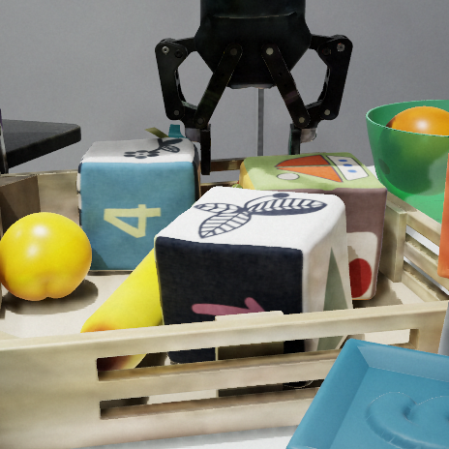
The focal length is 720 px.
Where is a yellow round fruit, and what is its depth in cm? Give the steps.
Pixel: (33, 267)
Opposite edges: (44, 212), (44, 297)
Size in the image = 297 − 212 = 85 px
Physical size ≈ 5.4 cm
Depth = focal length × physical size ÷ size in the image = 720 × 5.4 ÷ 85 = 45.7 cm
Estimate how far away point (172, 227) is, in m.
0.36
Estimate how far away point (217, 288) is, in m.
0.35
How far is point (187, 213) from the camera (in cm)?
37.8
